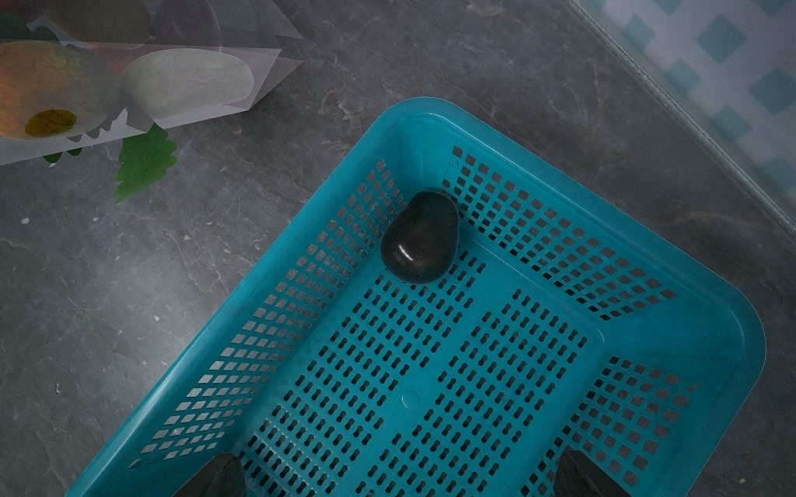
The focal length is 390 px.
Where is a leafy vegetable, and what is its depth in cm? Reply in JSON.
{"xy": [152, 155], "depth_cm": 26.5}
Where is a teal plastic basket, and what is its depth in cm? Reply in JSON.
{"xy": [698, 343], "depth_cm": 23.4}
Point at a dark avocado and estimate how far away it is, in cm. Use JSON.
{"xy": [411, 248], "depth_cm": 28.0}
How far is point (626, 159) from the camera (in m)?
0.344
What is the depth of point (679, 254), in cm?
22.1
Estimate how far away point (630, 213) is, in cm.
33.4
